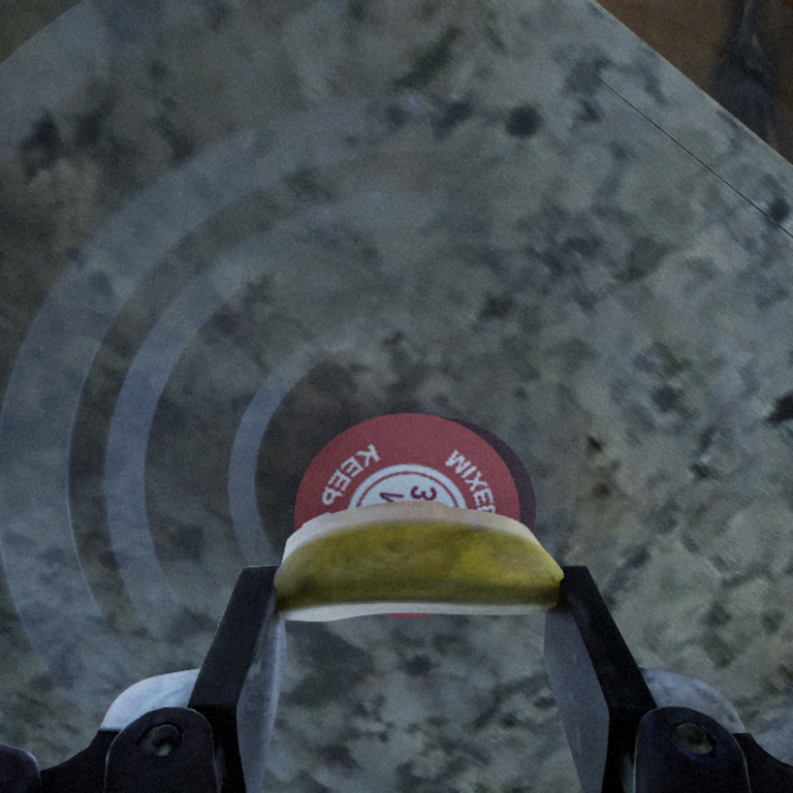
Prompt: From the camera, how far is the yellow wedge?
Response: 0.109 meters

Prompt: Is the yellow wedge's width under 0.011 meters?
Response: no

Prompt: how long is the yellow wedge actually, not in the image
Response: 0.048 meters

